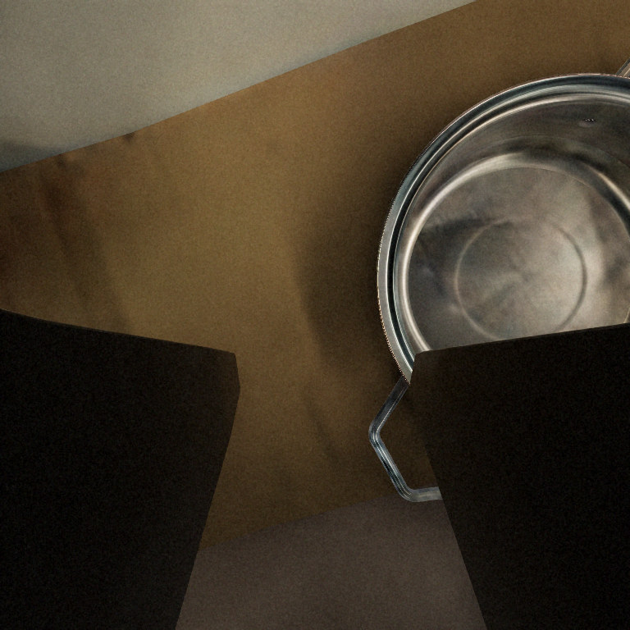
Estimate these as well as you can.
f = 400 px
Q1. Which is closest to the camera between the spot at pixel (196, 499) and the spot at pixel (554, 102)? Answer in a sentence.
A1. The nearer one is the spot at pixel (196, 499).

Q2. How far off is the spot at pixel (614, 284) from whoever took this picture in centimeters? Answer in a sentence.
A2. That's 12.8 centimetres.

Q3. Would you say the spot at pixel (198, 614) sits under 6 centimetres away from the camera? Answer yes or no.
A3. no

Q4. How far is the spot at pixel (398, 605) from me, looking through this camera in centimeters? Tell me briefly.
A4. Maybe 9.1 centimetres.

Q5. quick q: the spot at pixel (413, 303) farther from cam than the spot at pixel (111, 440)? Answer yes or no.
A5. yes

